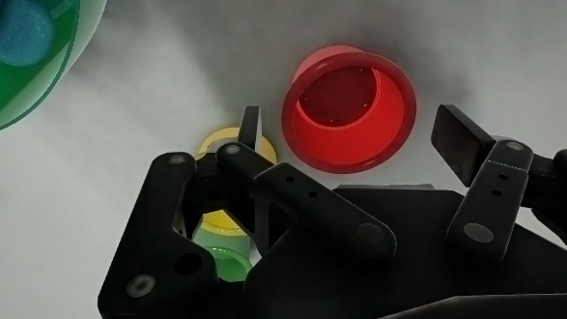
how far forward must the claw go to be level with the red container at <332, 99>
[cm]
3.2
